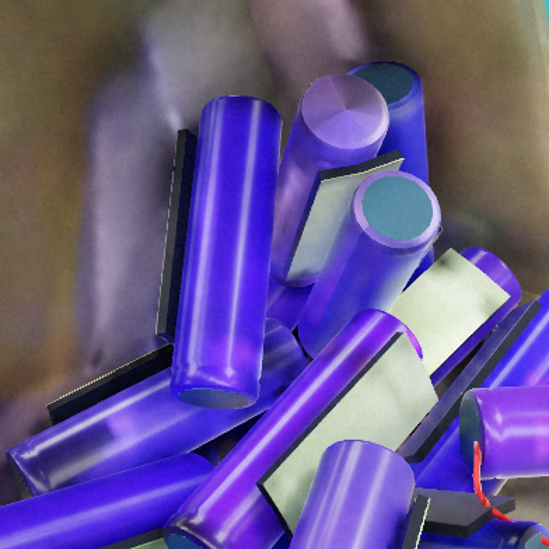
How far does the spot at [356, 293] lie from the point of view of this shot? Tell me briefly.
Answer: Maybe 26.1 cm.
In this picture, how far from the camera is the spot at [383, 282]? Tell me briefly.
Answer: The spot at [383, 282] sits about 25.4 cm away.
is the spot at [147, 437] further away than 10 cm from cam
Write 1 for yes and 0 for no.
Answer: 1
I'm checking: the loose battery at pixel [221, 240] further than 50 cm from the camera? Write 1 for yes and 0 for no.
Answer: 0
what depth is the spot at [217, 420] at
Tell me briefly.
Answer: Close to 26.2 cm.
